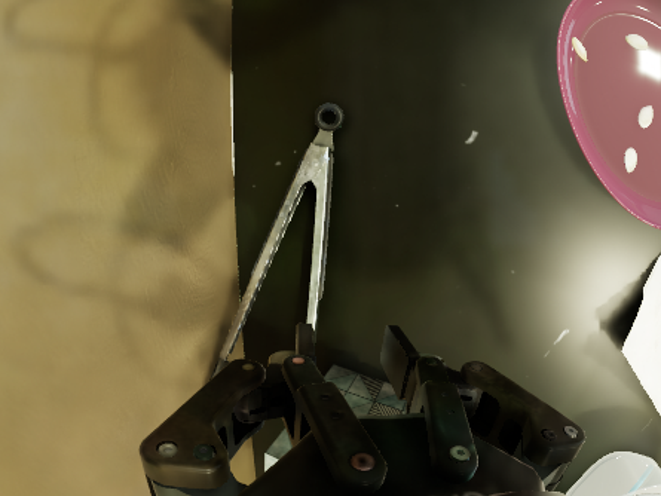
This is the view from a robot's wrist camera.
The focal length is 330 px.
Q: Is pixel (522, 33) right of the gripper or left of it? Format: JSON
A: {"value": "right"}
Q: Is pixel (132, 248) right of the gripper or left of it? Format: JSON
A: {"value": "left"}
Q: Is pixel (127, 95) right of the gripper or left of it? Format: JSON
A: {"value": "left"}
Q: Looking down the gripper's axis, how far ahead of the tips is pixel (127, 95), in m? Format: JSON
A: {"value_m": 0.07}
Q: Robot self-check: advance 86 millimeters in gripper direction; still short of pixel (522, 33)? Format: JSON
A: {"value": false}
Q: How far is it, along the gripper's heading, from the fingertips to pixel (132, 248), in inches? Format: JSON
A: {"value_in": 3}
